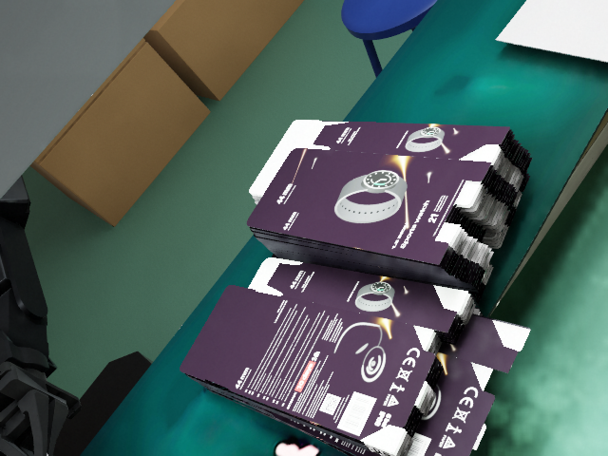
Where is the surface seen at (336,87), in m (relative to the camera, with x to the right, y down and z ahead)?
(0.105, -0.447, 2.355)

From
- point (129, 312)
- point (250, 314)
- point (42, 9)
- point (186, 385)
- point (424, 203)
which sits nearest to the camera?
point (42, 9)

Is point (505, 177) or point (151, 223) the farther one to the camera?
point (151, 223)

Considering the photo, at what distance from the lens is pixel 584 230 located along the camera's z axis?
0.670 metres

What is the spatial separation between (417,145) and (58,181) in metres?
2.038

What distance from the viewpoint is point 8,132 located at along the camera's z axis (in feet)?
1.075

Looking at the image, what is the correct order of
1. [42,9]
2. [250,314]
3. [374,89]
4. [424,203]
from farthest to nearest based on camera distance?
[374,89]
[250,314]
[424,203]
[42,9]

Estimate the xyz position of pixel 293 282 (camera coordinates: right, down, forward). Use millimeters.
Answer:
(-10, 52, 697)

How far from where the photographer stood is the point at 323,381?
1.985ft

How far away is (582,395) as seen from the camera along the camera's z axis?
58.1cm

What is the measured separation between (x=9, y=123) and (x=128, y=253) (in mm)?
2181

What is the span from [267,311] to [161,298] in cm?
156.9

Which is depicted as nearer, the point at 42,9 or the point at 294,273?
the point at 42,9

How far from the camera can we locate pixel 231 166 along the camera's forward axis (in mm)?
2423

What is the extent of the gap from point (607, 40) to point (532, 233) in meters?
0.215

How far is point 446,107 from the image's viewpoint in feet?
2.630

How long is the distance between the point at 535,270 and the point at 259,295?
0.846 feet

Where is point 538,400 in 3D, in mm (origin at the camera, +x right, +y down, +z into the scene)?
(190, 140, 599)

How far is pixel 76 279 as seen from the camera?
2.541m

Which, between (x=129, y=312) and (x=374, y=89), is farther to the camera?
(x=129, y=312)

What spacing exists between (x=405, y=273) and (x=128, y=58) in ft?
6.754

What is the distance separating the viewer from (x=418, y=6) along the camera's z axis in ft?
4.965

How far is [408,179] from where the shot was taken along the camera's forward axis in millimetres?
638
